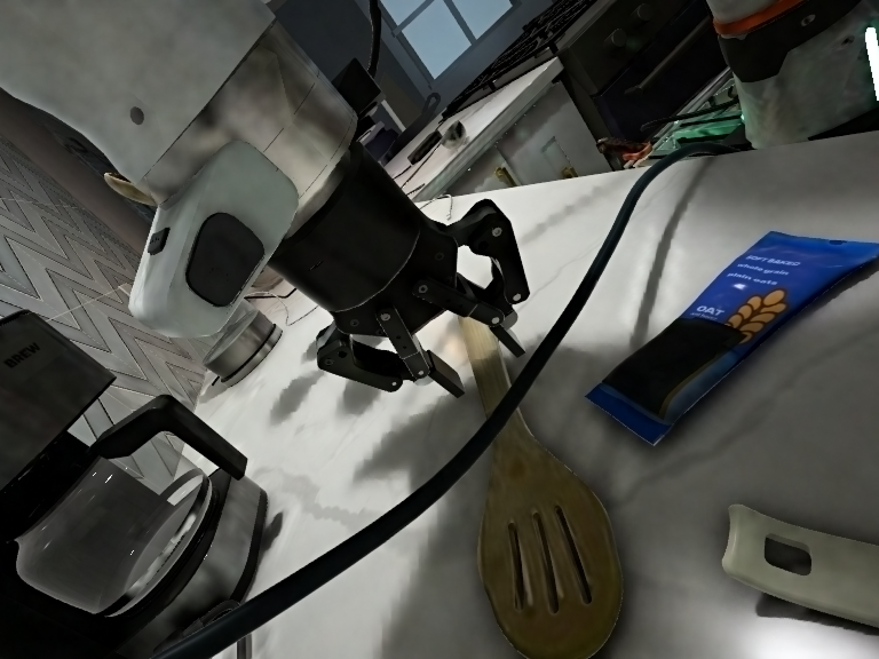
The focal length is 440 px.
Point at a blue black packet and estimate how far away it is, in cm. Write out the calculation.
Position in the image: (672, 375)
Edge pixels: (616, 418), (828, 240)
Span in pixels = sqrt((828 - 616)^2 + (418 - 240)^2) = 277 px
Actual span: about 13.0 cm
Distance from the camera = focal length * actual span / span in pixels = 440 * 13.0 / 277 = 20.6 cm
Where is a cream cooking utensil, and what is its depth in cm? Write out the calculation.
Position in the image: (832, 581)
Edge pixels: (846, 618), (866, 543)
Span in pixels = sqrt((866 - 846)^2 + (618 - 543)^2) = 78 px
Actual span: about 2.2 cm
Distance from the camera = focal length * actual span / span in pixels = 440 * 2.2 / 78 = 12.4 cm
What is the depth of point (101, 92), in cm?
14.2
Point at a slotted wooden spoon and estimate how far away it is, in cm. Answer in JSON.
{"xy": [583, 632], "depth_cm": 16.1}
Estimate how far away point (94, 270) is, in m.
1.128
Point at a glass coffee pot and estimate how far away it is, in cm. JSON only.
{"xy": [124, 550], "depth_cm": 30.7}
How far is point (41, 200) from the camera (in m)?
1.236
